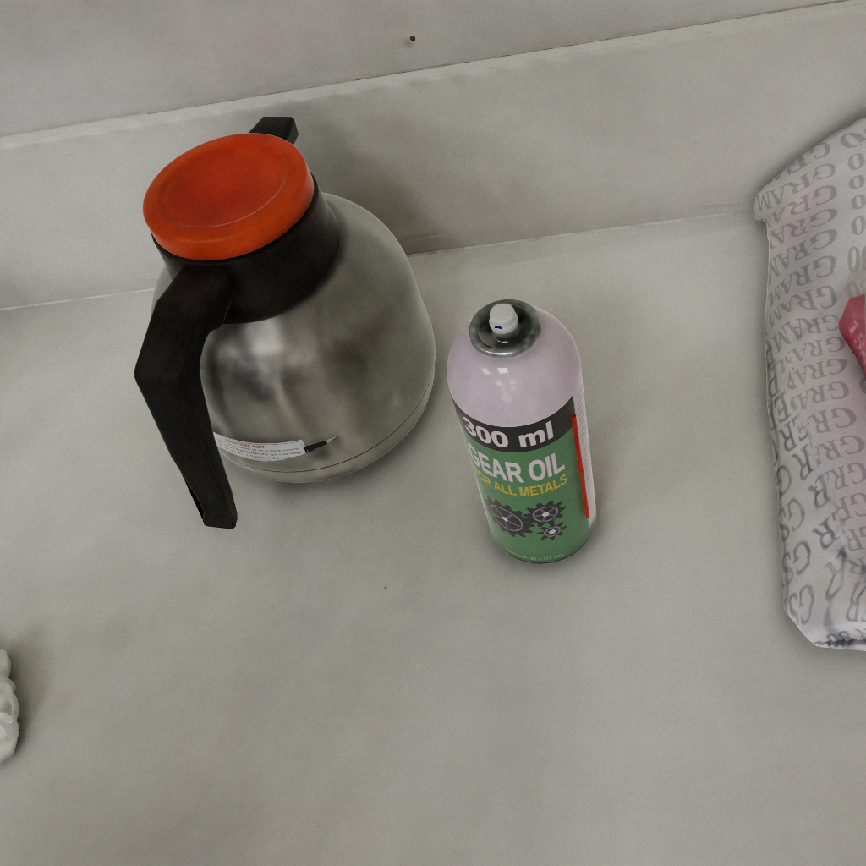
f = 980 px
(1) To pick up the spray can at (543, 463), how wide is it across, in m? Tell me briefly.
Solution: 0.061 m, roughly.
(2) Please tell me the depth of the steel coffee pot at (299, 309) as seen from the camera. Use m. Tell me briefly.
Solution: The steel coffee pot at (299, 309) sits about 0.533 m away.
